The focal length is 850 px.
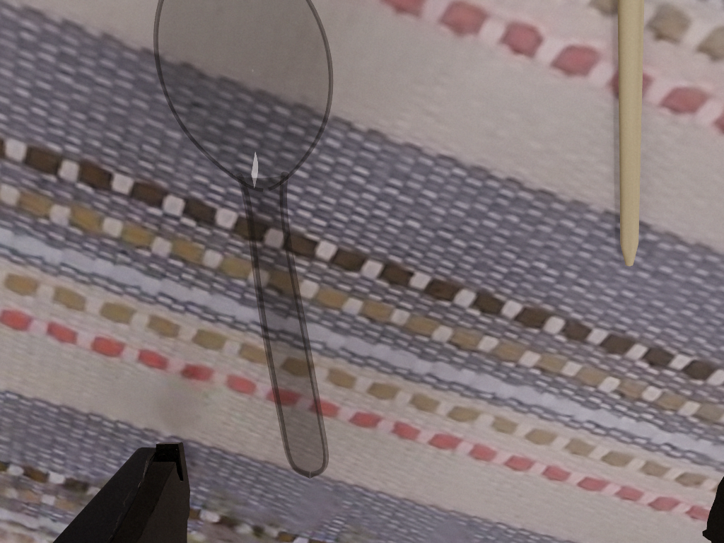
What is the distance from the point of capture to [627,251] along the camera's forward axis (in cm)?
21.6

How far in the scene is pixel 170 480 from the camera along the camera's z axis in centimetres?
9.4

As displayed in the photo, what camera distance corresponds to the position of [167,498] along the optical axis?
93mm

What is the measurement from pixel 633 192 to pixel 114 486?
151 mm

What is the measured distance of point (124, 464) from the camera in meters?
0.096

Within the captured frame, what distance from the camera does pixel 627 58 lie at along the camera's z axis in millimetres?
183

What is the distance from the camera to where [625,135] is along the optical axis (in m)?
0.195

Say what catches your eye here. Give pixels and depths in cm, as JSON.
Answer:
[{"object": "chopstick", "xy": [629, 149], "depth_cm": 19.7}]

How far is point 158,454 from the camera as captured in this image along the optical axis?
99 millimetres

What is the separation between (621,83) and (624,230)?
0.041 meters

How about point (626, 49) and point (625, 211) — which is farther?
point (625, 211)

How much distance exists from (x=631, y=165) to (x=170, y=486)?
143 millimetres

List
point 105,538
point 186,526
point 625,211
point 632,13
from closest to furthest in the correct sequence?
point 105,538 → point 186,526 → point 632,13 → point 625,211

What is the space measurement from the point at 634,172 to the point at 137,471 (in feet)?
0.478

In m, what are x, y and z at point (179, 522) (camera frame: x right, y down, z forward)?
(-0.021, 0.029, 0.099)

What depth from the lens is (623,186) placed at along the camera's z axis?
8.02 inches

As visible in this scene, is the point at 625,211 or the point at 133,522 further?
the point at 625,211

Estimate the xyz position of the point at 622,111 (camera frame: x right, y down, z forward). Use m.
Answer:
(0.058, -0.036, 0.191)
